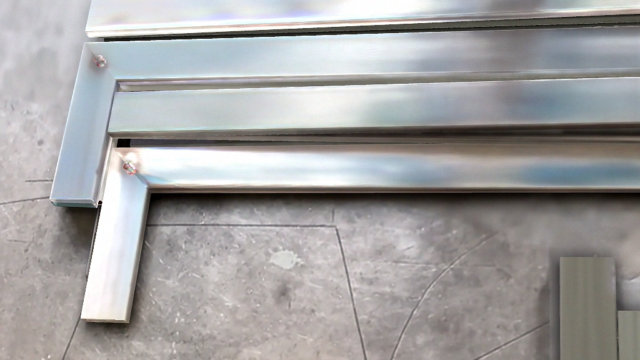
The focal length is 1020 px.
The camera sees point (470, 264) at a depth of 78 cm.
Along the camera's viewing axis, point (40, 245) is 87 cm out.
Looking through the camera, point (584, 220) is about 77 cm away.
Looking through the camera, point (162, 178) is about 86 cm away.
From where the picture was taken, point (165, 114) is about 86 cm away.
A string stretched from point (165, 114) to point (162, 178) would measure 5 cm.
